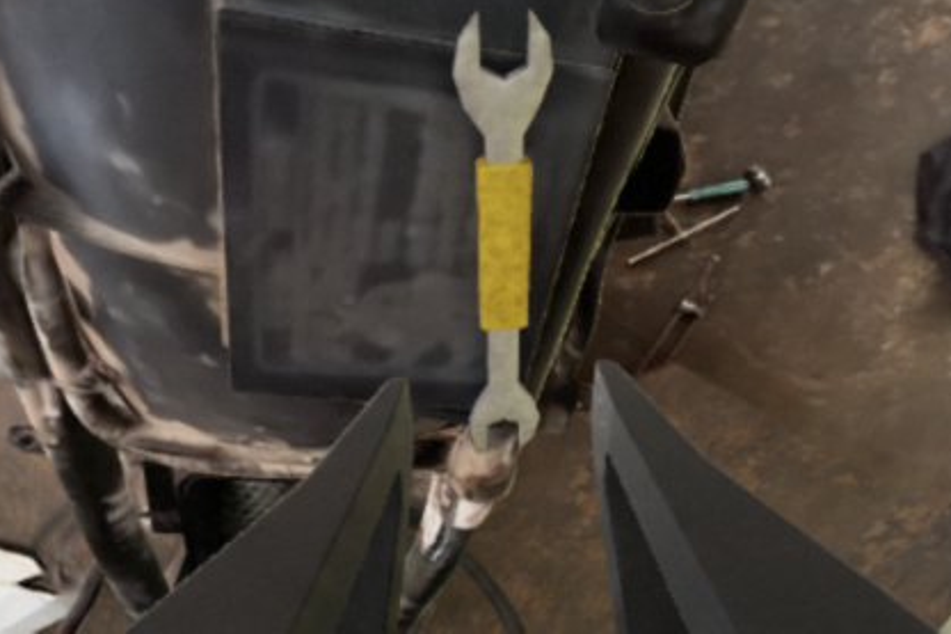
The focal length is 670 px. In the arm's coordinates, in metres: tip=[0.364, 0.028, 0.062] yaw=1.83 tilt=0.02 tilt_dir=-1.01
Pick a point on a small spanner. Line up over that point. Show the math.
Small spanner: at (510, 92)
Spot straight below the gripper: (502, 238)
Error right in the picture ≈ 0.002 m
Error up in the picture ≈ 0.035 m
Picture right, in the arm's axes = (cos(yaw), sin(yaw)) = (cos(1.83), sin(1.83)) = (-0.256, 0.967)
Picture up, in the arm's axes = (-sin(yaw), cos(yaw)) = (-0.967, -0.256)
Move = error right · picture right + error up · picture up = 0.002 · (-0.256, 0.967) + 0.035 · (-0.967, -0.256) = (-0.034, -0.007) m
Goal = tip + move = (0.364, 0.028) + (-0.034, -0.007) = (0.330, 0.021) m
Length of the move = √((-0.034)² + (-0.007)²) = 0.035 m
Already lined up (within 0.02 m)? 0.035 ≥ 0.02, so no
